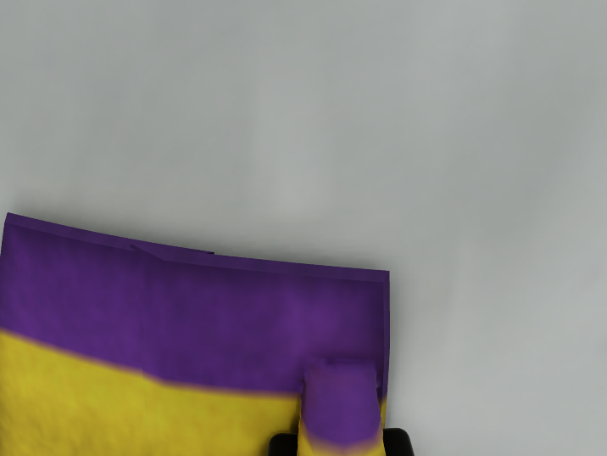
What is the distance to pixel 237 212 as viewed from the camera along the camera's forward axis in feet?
0.23

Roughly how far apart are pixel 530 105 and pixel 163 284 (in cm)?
6.3

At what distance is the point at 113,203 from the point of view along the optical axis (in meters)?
0.07

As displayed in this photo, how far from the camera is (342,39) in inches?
2.57

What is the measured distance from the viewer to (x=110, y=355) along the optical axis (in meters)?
0.07

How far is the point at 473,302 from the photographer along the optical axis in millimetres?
74

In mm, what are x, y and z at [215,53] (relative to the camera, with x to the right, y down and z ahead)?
(-13, -26, 66)

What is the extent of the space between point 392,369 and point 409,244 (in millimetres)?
22

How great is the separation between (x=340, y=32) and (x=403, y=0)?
1.1 centimetres

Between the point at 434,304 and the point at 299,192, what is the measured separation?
29 mm

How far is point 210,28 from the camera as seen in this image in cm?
6.5

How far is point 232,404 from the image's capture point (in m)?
0.07

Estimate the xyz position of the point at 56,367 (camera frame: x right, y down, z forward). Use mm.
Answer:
(-43, 26, 73)

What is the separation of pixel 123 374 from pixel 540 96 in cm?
8.2

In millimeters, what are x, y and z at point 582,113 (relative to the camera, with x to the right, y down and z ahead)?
(47, -18, 67)

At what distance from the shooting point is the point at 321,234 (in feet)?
0.24

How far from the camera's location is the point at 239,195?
2.80 inches
